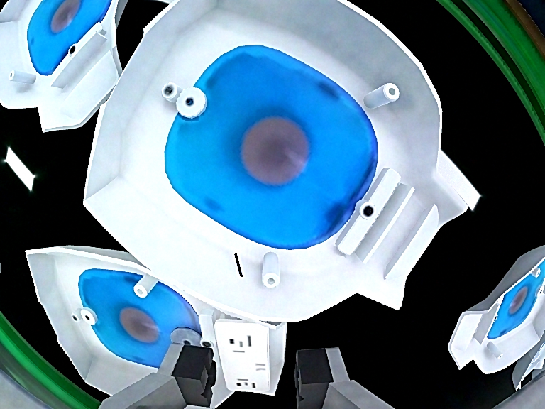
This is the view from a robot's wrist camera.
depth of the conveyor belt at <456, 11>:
6 cm.
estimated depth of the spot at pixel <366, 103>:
7 cm.
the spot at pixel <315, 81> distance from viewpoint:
7 cm.
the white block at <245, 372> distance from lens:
8 cm.
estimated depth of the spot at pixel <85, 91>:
6 cm.
